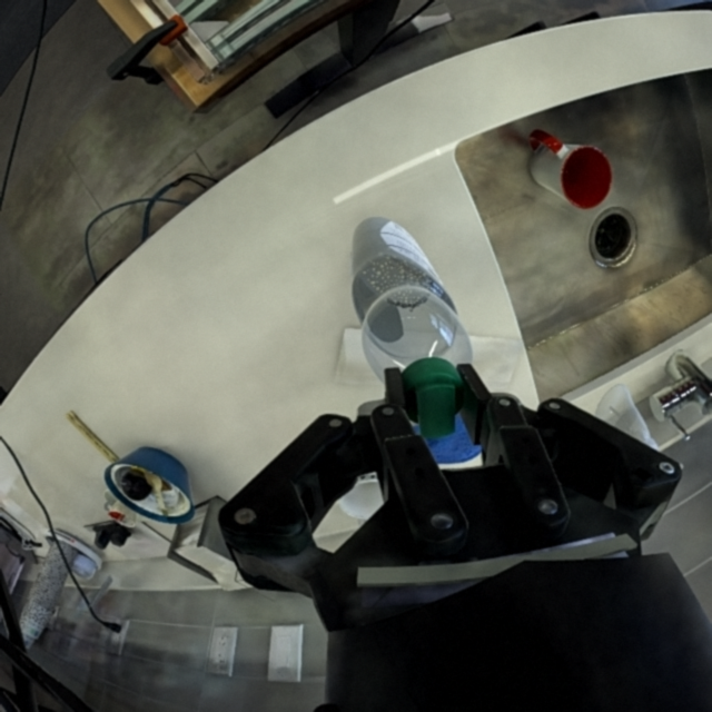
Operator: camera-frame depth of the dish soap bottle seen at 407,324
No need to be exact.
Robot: 17 centimeters
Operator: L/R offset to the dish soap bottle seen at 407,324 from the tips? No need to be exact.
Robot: left by 1 centimeter
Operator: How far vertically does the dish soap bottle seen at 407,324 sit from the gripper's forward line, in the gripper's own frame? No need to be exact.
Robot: up by 3 centimeters
